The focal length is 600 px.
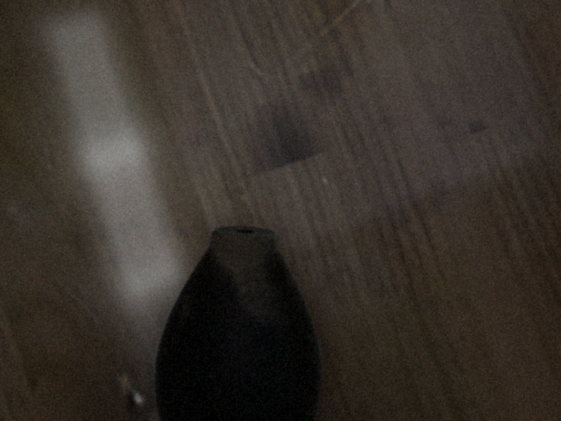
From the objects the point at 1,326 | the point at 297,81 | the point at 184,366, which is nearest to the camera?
the point at 184,366

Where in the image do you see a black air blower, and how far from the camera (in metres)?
[250, 314], 0.173 metres

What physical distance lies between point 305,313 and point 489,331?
9.0cm

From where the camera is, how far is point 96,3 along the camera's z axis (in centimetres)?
22.8

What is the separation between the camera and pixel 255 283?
176 mm

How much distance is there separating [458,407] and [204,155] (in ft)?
0.45

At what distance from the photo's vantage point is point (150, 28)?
230 millimetres

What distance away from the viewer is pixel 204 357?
0.17 meters

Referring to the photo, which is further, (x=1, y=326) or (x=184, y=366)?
(x=1, y=326)

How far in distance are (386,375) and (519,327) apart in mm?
57

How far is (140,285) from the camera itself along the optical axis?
8.65 inches

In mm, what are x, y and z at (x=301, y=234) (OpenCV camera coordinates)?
(8, 9, 229)

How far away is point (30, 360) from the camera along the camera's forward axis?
0.21 metres

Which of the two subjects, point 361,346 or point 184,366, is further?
point 361,346

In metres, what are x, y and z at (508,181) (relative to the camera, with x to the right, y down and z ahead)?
(0.092, -0.012, 0.242)

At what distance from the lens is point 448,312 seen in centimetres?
23.4

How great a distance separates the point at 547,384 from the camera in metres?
0.24

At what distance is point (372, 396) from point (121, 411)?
0.09 meters
